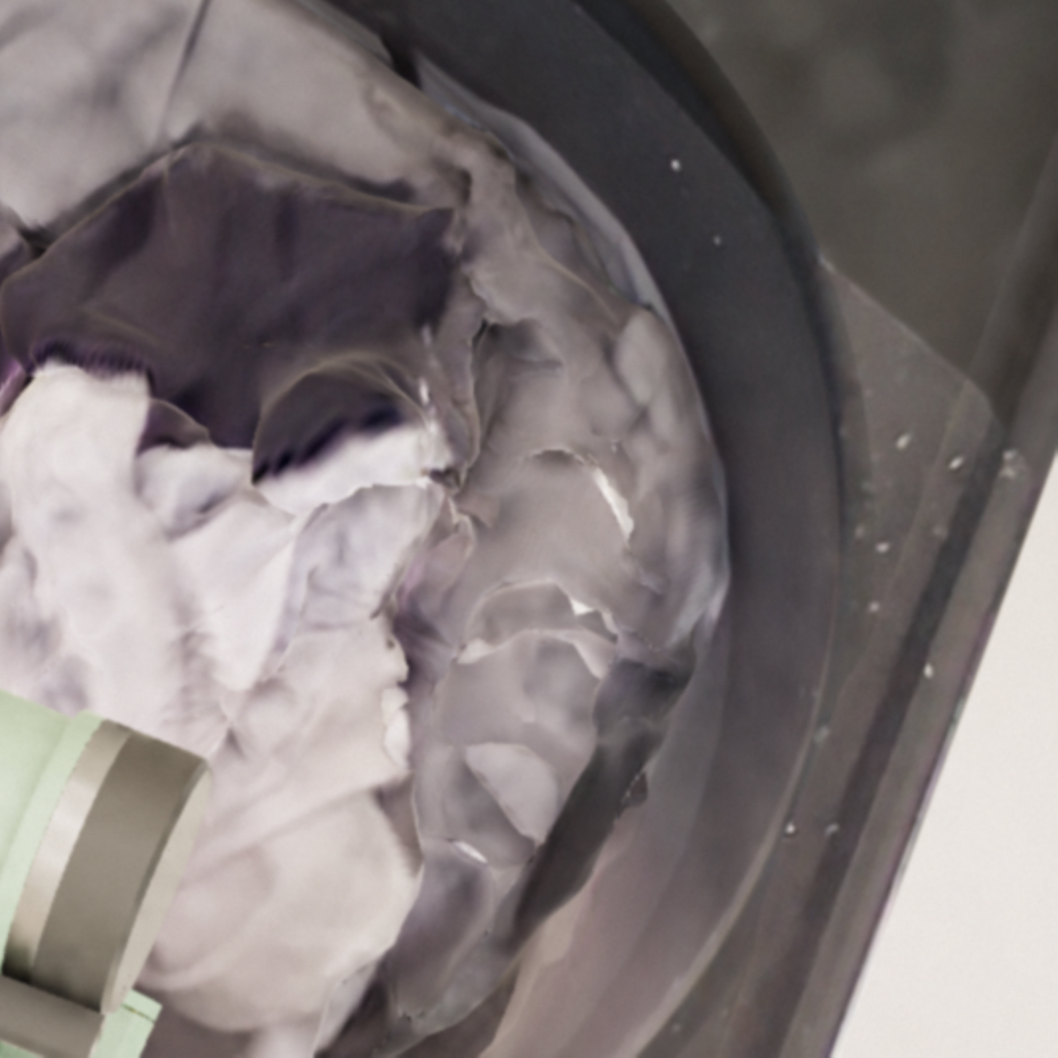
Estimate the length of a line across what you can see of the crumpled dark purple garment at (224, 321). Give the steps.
Physical size ≈ 12.5 cm
Endpoints: (23, 267), (473, 388)
Apparent size = sqrt((473 - 23)^2 + (388 - 267)^2) = 466 px
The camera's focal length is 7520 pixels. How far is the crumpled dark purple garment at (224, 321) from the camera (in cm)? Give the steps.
Depth = focal length * physical size / apparent size = 7520 * 12.5 / 466 = 201.7 cm
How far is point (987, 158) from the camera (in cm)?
199.9
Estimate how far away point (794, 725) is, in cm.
195.4
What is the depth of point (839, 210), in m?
1.991
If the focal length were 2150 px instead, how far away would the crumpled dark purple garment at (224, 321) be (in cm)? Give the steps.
Depth = focal length * physical size / apparent size = 2150 * 12.5 / 466 = 57.7 cm
